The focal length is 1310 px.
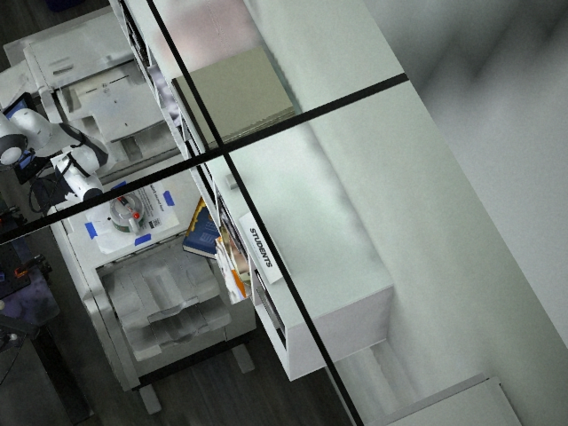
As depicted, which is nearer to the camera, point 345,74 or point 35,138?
point 345,74

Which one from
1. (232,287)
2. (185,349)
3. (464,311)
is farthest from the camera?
(185,349)

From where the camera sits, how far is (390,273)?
135.97 inches

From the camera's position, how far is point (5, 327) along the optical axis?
3611 mm

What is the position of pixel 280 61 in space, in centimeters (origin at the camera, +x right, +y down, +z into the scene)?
(-1.1, -42.8, 371.2)

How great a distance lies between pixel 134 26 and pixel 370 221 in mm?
1065

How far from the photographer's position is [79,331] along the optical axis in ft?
17.521

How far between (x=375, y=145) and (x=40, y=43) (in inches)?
74.85

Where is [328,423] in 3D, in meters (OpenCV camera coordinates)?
(0.176, 0.826, 5.140)

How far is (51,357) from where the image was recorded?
519.8cm

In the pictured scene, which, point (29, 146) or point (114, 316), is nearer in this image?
point (29, 146)

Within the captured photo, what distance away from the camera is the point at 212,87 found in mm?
3692

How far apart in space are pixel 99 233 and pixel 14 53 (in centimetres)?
87.7

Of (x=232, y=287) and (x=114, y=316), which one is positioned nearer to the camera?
(x=232, y=287)

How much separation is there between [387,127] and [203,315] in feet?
5.393

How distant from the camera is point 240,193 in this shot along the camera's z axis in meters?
3.582

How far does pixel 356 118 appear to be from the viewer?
10.340ft

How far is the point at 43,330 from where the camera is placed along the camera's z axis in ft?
16.294

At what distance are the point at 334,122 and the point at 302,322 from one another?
1.722ft

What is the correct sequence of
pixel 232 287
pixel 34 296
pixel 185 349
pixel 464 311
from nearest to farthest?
pixel 464 311, pixel 232 287, pixel 34 296, pixel 185 349

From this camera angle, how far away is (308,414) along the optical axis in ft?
16.925

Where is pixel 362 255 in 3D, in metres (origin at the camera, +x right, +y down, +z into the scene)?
(0.209, 0.112, 3.493)

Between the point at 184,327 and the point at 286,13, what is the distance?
1.371 meters
